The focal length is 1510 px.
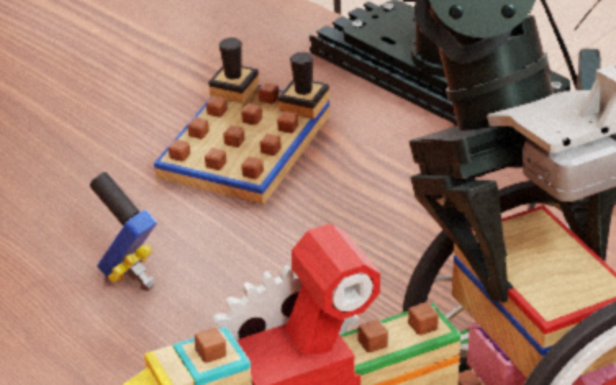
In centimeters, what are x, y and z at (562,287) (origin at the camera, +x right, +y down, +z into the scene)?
(14.3, 5.3, 85.6)

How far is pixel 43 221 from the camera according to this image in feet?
3.790

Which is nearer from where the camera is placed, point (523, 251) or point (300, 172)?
point (523, 251)

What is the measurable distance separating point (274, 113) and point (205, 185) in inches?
3.74

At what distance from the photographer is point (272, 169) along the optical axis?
1.166 m

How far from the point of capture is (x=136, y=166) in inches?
47.46

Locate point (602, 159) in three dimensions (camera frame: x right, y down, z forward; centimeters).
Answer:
(15.1, -1.7, 77.8)

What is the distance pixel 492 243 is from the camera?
0.838 metres

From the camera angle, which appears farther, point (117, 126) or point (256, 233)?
point (117, 126)

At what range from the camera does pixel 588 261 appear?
34.42 inches

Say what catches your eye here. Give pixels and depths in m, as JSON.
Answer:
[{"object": "geared crank", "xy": [138, 228], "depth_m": 1.044}, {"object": "fork", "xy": [305, 349], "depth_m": 0.805}, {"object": "studded rectangular board", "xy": [253, 146], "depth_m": 1.191}]

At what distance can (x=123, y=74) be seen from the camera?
131.2cm

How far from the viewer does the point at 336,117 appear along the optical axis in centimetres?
124.5

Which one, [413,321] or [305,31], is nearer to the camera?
[413,321]

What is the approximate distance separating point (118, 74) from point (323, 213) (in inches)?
10.63

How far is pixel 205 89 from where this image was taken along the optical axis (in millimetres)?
1287

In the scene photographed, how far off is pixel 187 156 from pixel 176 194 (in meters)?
0.032

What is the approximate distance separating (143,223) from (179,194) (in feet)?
0.424
